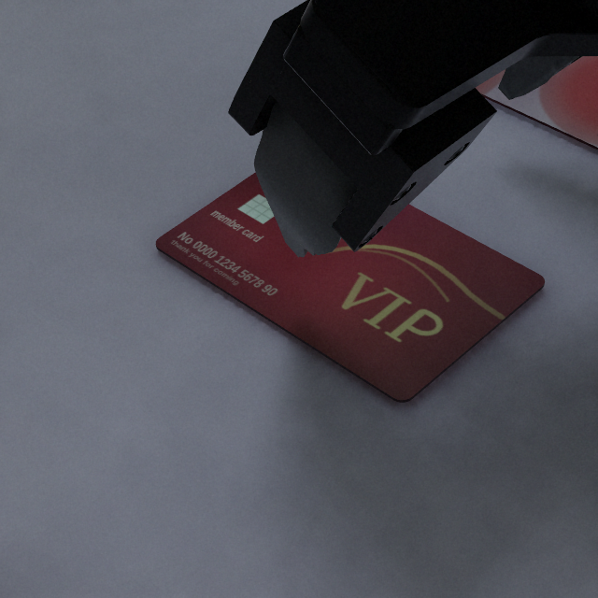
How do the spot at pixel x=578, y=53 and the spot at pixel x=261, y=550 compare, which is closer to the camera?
The spot at pixel x=578, y=53 is the nearer one.
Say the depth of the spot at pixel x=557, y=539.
It's about 11.8 in away.
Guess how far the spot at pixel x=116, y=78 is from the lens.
Close to 17.0 in.
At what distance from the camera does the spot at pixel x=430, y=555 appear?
Close to 11.8 in.
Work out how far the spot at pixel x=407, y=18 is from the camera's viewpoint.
9.5 in, roughly.
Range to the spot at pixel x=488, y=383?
The camera is 13.1 in from the spot at pixel x=488, y=383.
